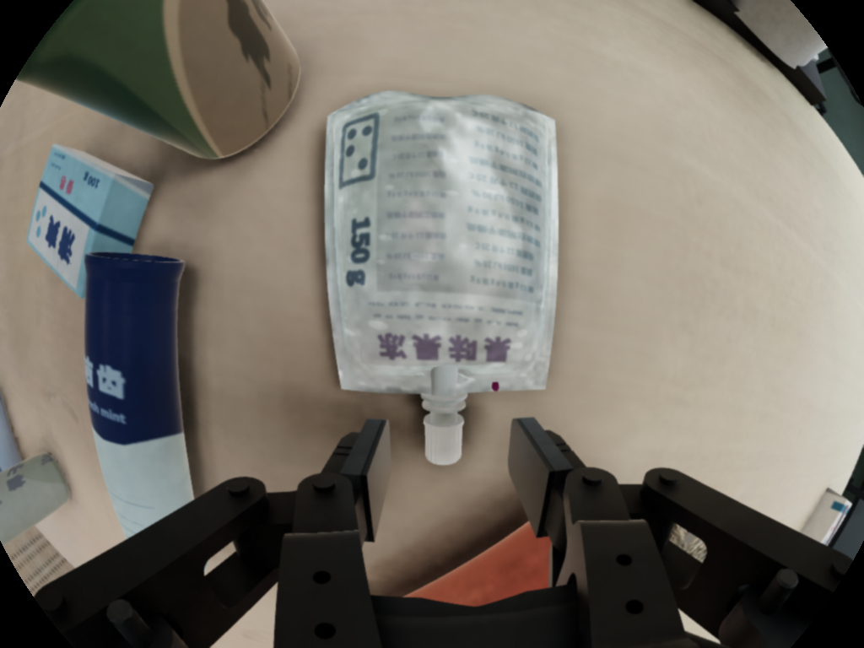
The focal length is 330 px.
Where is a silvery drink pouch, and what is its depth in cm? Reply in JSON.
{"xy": [467, 172], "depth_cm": 9.1}
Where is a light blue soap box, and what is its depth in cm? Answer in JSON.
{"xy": [68, 229], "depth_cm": 8.8}
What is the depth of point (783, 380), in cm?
12.8
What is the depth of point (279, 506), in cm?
6.0
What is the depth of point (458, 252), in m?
0.096
